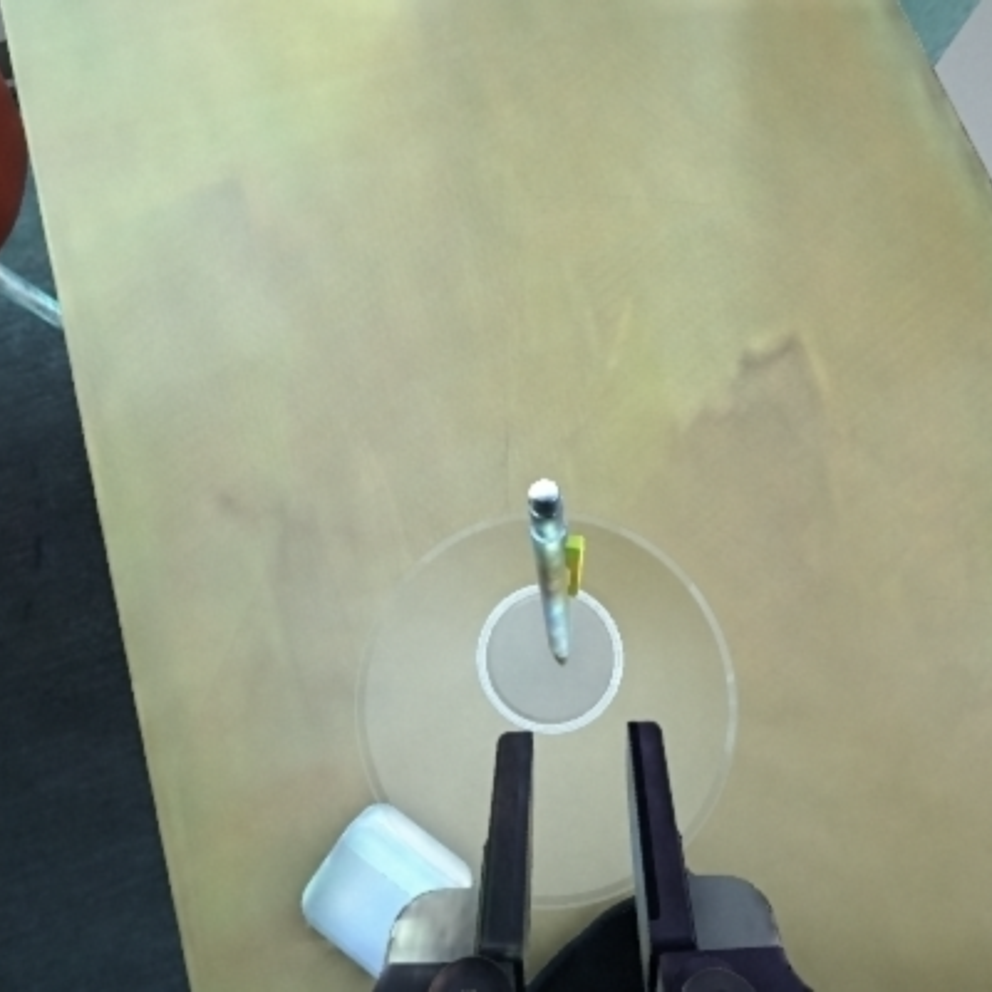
L/R offset to the spot at (259, 256) from the tips?
Options: 15 cm to the left | 15 cm to the right
15 cm to the left
Would the tool's pointing direction hit within 3 cm of the spot at (638, 264)?
Options: No | Yes
No
Right or left: which way to slide the gripper toward the spot at (355, 410)?
Options: left | right
left
What's the approach distance from the fingertips to the pen?
Options: 5 cm | 3 cm
3 cm
Would moving the gripper 50 cm in its pointing direction leave it still before the spot at (259, 256)?
Options: No | Yes
No
